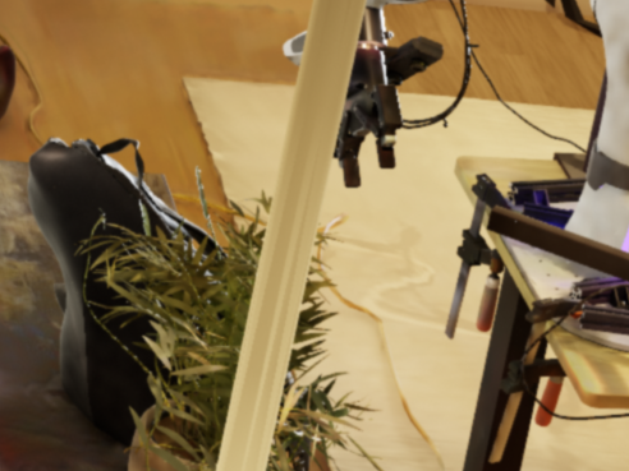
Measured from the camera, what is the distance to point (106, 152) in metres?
4.344

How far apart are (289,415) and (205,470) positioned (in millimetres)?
176

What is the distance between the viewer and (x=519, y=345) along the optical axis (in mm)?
5060

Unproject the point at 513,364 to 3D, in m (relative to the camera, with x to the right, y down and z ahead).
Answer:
(0.264, 0.171, 4.730)

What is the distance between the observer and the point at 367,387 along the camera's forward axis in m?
6.324

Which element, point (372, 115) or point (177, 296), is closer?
point (177, 296)

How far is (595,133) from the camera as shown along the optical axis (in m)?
5.124

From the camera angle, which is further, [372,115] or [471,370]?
[471,370]

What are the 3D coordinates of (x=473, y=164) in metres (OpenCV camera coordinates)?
(0.229, -0.103, 5.137)

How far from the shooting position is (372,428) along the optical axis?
6194mm

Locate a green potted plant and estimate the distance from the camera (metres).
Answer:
(234, 281), 4.087 metres

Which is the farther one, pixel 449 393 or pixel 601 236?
pixel 449 393

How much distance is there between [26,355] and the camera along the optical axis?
15.167 feet

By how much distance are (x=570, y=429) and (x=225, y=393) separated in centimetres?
228.3

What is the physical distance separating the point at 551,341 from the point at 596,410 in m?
1.708

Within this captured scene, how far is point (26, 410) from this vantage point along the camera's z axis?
449.4cm

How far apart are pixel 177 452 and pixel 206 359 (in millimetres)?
193

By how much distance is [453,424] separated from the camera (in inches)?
246.40
